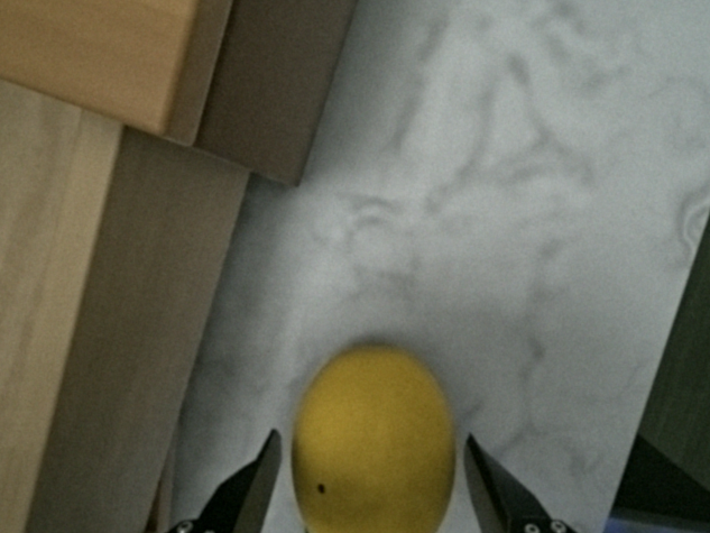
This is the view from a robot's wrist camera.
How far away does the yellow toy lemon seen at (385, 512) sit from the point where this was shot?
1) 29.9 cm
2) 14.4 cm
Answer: 2
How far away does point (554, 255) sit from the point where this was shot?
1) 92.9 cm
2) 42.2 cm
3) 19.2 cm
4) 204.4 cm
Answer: 3
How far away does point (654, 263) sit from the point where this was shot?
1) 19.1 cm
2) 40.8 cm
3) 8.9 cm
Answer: 1
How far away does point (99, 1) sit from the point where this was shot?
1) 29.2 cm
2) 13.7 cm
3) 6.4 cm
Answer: 3
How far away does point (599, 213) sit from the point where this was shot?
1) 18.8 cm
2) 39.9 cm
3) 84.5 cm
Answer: 1
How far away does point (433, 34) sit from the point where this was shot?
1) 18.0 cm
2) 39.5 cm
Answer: 1
